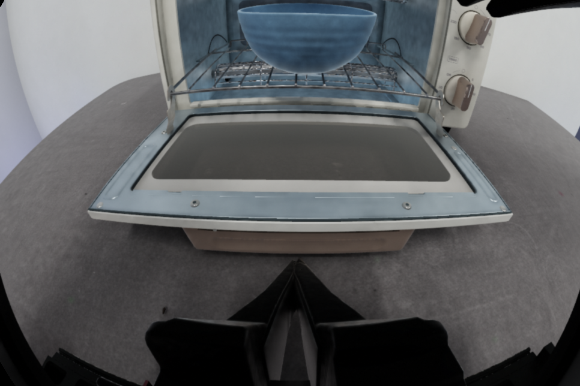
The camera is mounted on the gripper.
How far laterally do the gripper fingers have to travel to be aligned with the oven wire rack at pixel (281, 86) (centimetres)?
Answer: left by 0.9 cm
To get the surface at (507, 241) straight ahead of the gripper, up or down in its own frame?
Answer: down
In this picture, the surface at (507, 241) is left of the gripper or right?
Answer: right
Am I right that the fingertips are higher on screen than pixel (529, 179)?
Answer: no
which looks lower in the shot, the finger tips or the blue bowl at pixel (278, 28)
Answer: the finger tips
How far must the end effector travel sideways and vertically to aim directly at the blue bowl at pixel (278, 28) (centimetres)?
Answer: left by 0.9 cm, then up by 14.0 cm
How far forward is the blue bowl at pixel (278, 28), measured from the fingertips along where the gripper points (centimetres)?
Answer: 5.8 cm
